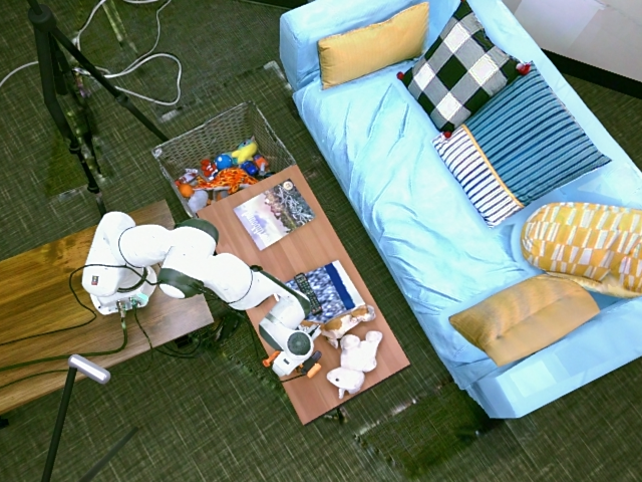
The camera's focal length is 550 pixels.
1. Please report the distance between the lens and the magazine located at x=261, y=211.
1. 2.1 m
2. 4.2 m
3. 8.1 m
4. 15.9 m
1.
2. I'd like the distance from the camera to the small yellow pillow located at x=398, y=50.
1. 1.5 m
2. 3.7 m
3. 2.3 m
3.
3. How far is the white plush unicorn located at x=353, y=364 from where the picture was taken?
1. 1.9 m
2. 1.0 m
1.
